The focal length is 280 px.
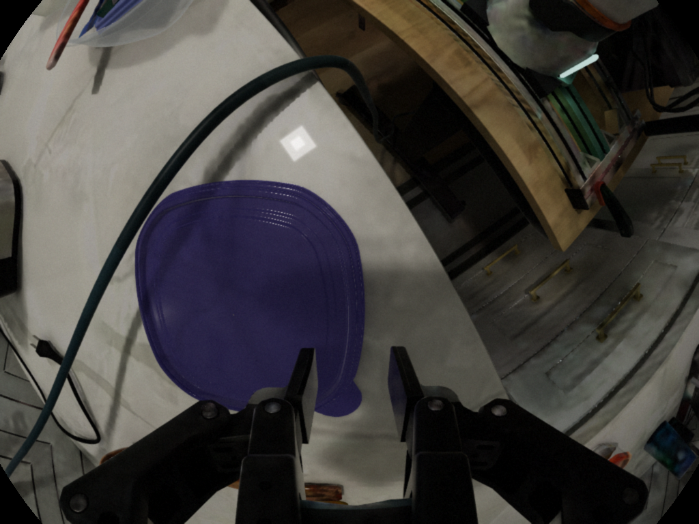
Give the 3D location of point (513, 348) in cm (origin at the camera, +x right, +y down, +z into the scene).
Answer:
(35.3, 18.5, 50.6)

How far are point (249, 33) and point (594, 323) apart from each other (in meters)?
0.667

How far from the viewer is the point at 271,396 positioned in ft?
0.269

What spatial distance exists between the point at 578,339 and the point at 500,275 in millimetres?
417

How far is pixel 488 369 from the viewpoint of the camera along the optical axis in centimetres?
18.7

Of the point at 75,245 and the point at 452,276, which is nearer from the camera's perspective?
the point at 75,245

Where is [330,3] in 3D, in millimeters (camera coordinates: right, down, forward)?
(-87, -1161, 867)

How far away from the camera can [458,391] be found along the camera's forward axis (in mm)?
191

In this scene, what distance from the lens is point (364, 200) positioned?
0.163 metres

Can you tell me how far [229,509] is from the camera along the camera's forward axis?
0.778 feet

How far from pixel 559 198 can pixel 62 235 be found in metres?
0.638

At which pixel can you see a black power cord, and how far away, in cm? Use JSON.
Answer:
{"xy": [82, 407], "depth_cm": 20.0}

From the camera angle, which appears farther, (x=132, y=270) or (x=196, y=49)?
(x=132, y=270)

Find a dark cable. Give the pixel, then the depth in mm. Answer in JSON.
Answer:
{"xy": [122, 243], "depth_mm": 120}

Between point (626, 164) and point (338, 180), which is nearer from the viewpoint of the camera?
point (338, 180)

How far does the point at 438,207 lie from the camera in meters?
1.052

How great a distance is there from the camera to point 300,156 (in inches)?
6.21

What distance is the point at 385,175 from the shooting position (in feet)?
0.525

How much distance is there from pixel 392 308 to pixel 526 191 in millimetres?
328
